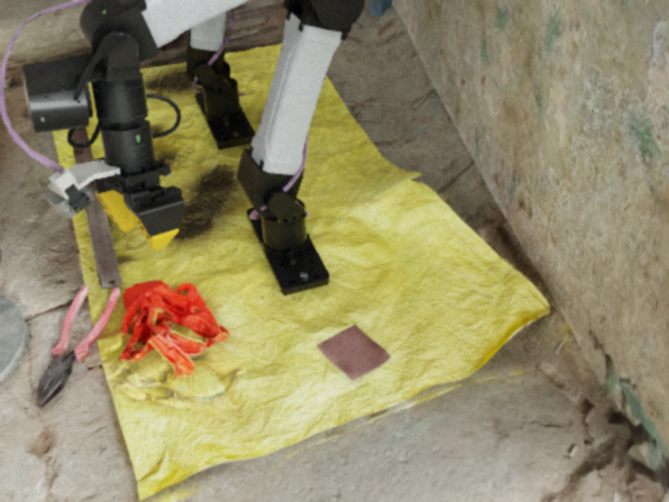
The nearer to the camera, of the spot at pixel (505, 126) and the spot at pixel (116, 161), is the spot at pixel (116, 161).
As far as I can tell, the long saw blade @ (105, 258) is 111.9cm from the camera.
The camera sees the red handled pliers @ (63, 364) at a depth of 96.3cm.
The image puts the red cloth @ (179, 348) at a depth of 93.2cm.
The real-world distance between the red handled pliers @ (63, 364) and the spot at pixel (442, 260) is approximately 51.4cm.
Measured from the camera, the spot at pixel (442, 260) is 105.5cm away.
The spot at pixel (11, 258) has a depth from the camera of 115.3cm.
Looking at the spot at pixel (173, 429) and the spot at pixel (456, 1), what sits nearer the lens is the spot at pixel (173, 429).
